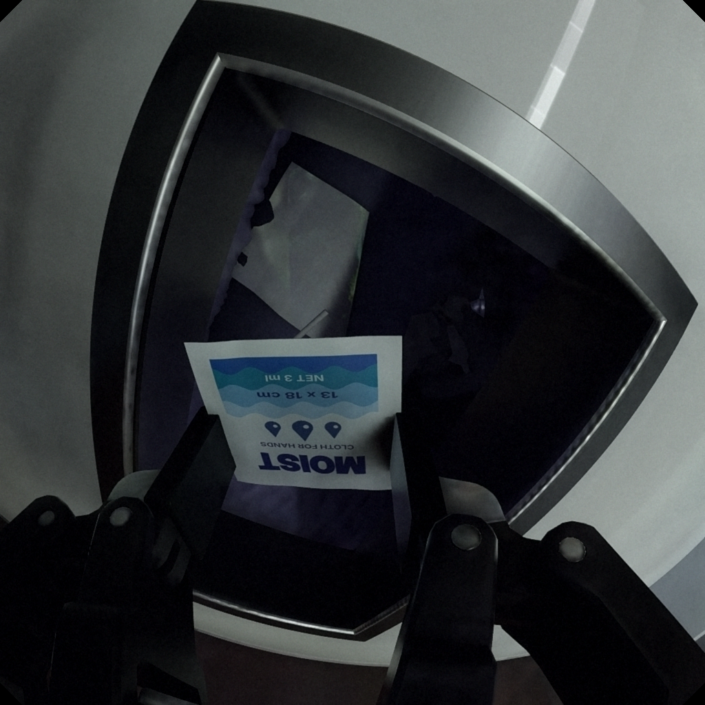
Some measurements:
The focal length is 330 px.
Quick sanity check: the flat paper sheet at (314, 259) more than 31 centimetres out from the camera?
yes
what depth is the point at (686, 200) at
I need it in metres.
0.062 metres
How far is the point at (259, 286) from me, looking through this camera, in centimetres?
43.9 centimetres
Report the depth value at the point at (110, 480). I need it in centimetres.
11.1 centimetres
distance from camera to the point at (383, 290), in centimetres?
45.8 centimetres
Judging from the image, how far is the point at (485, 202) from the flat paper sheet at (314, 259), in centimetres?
33.3 centimetres
